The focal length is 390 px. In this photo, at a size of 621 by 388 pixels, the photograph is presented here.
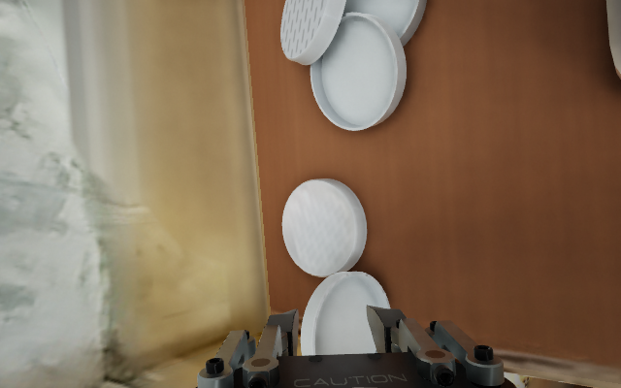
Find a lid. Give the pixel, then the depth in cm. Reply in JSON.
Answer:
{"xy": [339, 220], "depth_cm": 33.3}

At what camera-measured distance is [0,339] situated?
0.276 metres

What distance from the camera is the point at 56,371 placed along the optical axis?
298mm

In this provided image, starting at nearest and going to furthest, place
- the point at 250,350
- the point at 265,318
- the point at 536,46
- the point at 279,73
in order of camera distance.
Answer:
the point at 250,350 → the point at 536,46 → the point at 279,73 → the point at 265,318

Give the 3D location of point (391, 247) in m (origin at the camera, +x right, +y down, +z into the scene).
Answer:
(0.065, 0.043, 0.317)

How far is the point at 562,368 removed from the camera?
0.242 meters

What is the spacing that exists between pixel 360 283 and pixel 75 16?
333 millimetres

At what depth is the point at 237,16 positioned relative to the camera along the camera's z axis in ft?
1.564

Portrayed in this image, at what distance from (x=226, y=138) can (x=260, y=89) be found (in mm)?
69

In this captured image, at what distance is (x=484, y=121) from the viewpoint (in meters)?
0.269

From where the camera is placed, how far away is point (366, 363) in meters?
0.128

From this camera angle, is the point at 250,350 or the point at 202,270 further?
the point at 202,270

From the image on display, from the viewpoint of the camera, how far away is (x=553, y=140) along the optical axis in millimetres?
243

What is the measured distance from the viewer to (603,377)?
0.751ft

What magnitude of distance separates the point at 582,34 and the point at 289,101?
9.41 inches

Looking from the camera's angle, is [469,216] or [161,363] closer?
[469,216]

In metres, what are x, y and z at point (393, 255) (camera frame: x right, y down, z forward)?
(0.067, 0.050, 0.316)

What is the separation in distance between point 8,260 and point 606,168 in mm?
399
